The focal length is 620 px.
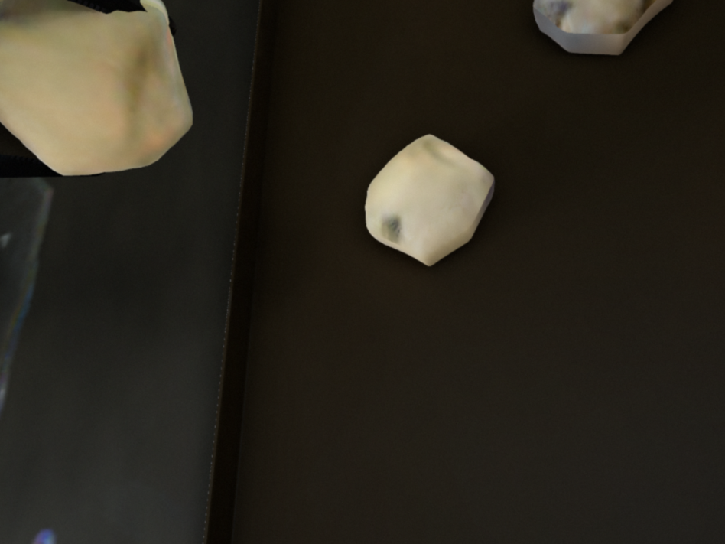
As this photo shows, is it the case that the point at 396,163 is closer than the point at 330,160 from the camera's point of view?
Yes

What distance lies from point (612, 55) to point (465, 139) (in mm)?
61

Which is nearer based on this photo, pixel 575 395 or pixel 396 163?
pixel 575 395

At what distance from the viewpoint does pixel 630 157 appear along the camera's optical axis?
0.677 feet

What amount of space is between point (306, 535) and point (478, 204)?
0.117 m

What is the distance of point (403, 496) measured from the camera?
0.603 feet

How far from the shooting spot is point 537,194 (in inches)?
8.30

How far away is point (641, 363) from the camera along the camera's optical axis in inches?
7.06

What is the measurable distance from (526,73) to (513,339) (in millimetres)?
105

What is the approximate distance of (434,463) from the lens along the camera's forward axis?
0.185 metres

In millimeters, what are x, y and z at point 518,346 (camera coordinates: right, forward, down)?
(49, 192, 23)

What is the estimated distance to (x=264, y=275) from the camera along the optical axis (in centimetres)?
23.0

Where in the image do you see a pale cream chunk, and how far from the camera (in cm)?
(96,72), 12.0 cm

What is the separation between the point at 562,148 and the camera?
0.706 feet

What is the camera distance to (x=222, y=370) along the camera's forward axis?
0.205 metres

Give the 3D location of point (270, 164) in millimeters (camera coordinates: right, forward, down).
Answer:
(-37, 251, -44)

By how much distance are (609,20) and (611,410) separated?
0.130 meters
